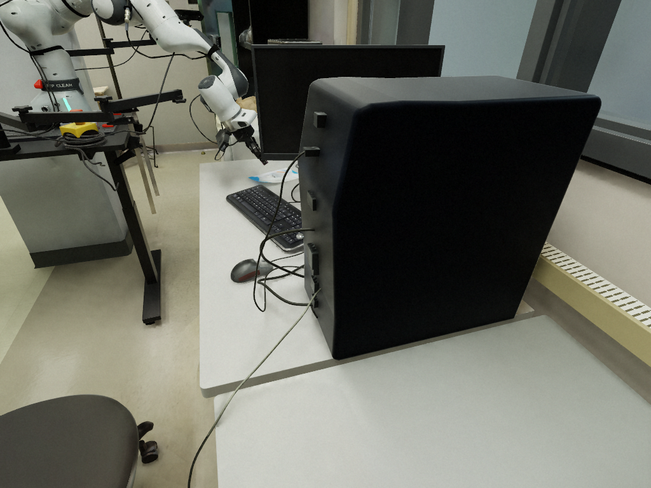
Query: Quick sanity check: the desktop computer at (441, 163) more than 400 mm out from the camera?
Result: yes
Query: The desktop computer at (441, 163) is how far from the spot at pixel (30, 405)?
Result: Close to 1075 mm.
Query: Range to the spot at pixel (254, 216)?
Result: Its depth is about 1196 mm.
